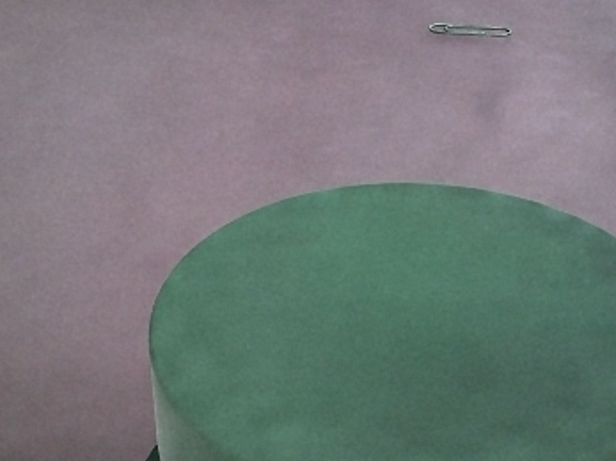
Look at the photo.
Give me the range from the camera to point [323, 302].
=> ~13.1 cm
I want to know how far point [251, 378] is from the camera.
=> ~12.1 cm
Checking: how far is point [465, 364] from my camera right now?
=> ~12.1 cm
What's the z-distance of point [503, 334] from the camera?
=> ~12.5 cm
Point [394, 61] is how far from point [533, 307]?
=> ~28.4 cm
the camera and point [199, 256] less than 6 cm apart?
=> nope
